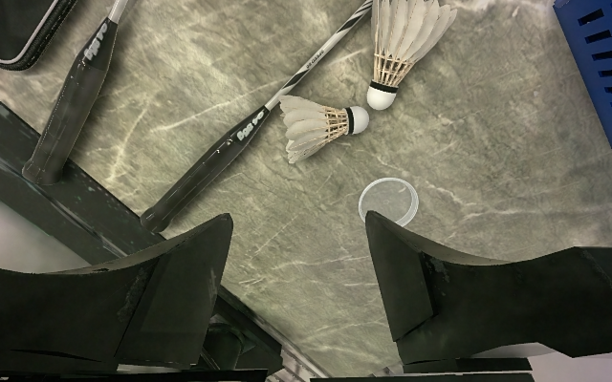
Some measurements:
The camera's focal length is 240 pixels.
Quick one: depth of the badminton racket at x=98, y=59?
Around 23.2 cm.
Where along the depth axis is the surface at x=263, y=355, counting from the camera?
Close to 36.2 cm.
hey which is further back, the surface at x=140, y=93 or the surface at x=520, y=13
The surface at x=140, y=93 is more distant.
I'd like to know how much farther the surface at x=32, y=265 is than the surface at x=229, y=155 from where the camera is.
Close to 9.9 cm.
Report the point-to-point distance between the surface at x=349, y=45 and the badminton racket at x=98, y=59.
Somewhere around 24.1 cm.
Looking at this photo, what's the depth of the surface at x=257, y=314?
Estimated at 37.1 cm.
